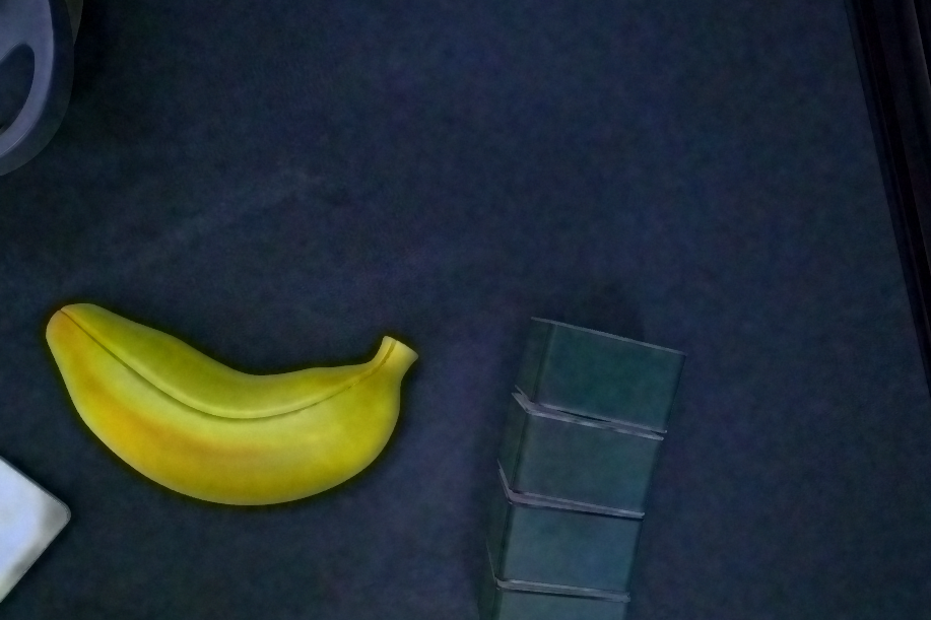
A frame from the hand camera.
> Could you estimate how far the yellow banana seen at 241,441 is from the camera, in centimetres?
17 cm.
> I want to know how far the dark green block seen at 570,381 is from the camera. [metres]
0.18 m.
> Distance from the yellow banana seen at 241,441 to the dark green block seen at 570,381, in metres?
0.08 m.
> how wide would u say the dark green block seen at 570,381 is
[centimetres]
2 cm.
